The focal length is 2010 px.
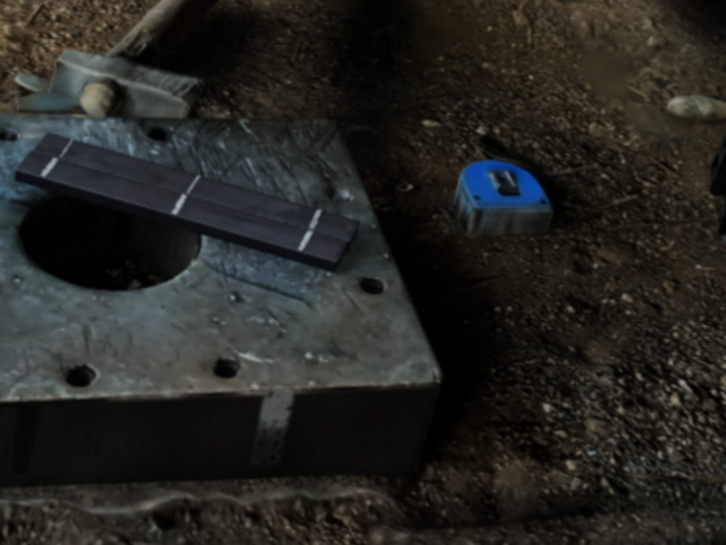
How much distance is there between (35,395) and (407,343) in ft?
0.741

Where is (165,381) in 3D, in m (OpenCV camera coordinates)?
(-0.111, 0.061, 1.132)

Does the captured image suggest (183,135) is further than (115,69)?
No

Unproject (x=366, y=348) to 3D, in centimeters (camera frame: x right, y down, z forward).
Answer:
(0.2, 4.5, 118.4)

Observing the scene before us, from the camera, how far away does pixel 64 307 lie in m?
1.172

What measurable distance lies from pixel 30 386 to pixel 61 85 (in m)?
0.404

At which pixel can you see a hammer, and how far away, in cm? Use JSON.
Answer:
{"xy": [122, 96], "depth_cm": 144.6}

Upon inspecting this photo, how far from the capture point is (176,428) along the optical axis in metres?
1.140

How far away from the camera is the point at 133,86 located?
1441 millimetres

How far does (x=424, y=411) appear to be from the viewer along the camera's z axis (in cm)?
118.0

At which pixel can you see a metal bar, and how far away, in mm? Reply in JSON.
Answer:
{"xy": [255, 232], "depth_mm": 1246}

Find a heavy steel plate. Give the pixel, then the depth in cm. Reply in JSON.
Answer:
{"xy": [82, 386], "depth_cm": 113.6}

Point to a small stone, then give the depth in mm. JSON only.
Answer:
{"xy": [700, 108], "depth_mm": 1579}

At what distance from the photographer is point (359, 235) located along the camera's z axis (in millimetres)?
1276

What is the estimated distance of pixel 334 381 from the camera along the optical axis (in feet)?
3.790

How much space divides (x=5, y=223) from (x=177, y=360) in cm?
16.1

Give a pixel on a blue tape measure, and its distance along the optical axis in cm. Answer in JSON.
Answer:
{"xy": [488, 198], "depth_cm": 141.1}

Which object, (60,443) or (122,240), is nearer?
(60,443)

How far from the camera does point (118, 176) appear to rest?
4.175 feet

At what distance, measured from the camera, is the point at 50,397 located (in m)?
1.107

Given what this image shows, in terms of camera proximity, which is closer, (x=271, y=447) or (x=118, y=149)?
(x=271, y=447)

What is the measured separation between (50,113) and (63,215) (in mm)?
198
